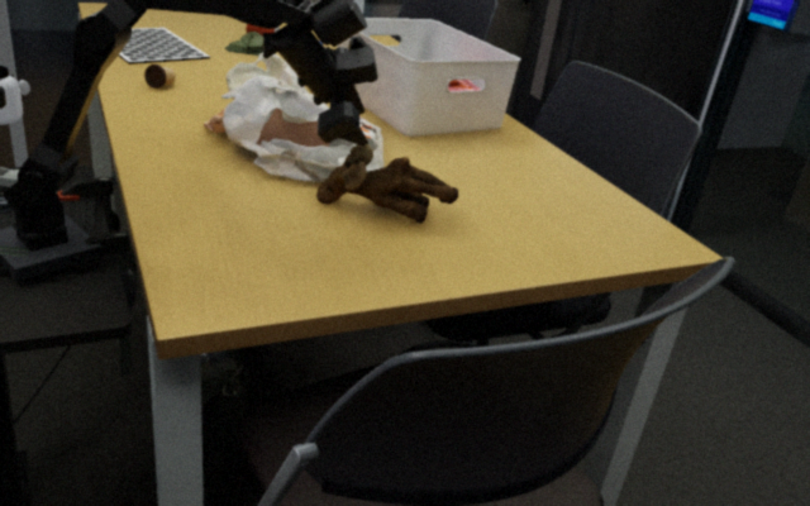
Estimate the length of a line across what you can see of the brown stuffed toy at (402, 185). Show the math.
True size ≈ 21.1 cm
Edge pixels: (333, 171), (457, 197)
Apparent size = √((457 − 333)² + (197 − 171)²) = 127 px
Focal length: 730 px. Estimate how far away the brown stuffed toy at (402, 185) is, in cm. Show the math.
Depth = focal length × true size ÷ apparent size = 730 × 21.1 ÷ 127 = 121.3 cm
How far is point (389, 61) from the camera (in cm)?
157.0
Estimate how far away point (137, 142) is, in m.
1.38
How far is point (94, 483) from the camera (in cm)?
192.8
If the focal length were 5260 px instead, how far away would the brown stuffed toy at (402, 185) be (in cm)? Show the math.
Depth = focal length × true size ÷ apparent size = 5260 × 21.1 ÷ 127 = 873.9 cm
